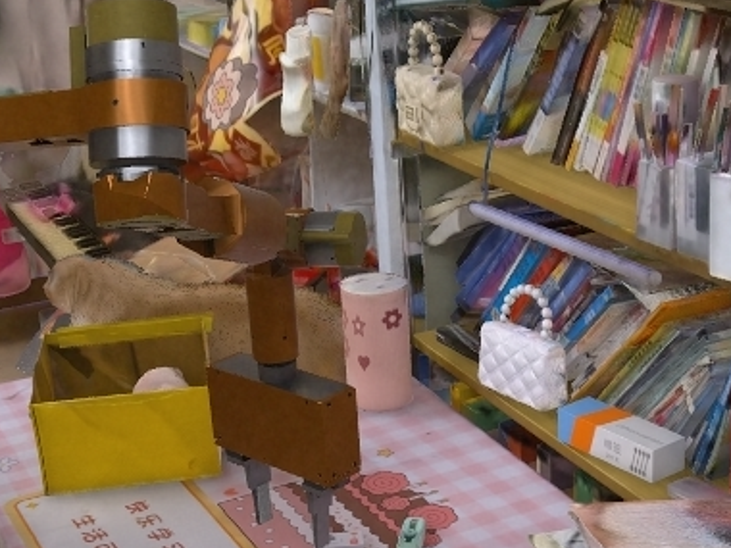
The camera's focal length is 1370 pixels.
farther from camera: the pink cylinder tin @ (372, 383) than the leaning books @ (660, 337)? Yes or no?
Yes.
Is pixel (708, 310) out past 0.65 m from the camera? Yes or no?
Yes.
What's the depth to the yellow box @ (100, 435)?
1.6 m.
Looking at this photo, what's the depth of pixel (43, 408)?
1.5 m.
Measure the straight-line distance from the pink cylinder tin @ (372, 383) to the yellow box @ (100, 435).
0.4 m.
